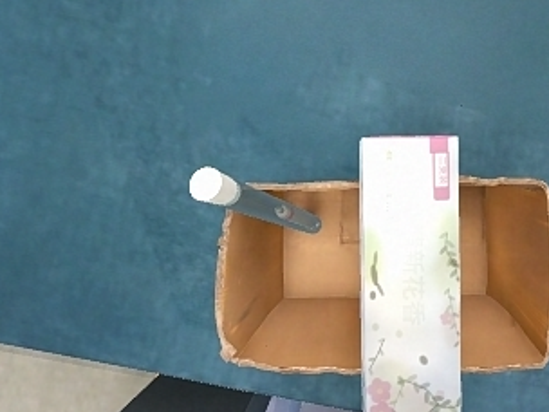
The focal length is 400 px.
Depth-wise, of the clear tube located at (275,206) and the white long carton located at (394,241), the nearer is the white long carton.
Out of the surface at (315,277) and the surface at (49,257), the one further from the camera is the surface at (49,257).
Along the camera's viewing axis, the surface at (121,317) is fifty-one centimetres out.
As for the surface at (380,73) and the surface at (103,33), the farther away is the surface at (103,33).
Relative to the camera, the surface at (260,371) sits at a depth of forty-eight centimetres.
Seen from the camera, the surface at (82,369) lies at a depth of one hundred forty-three centimetres.
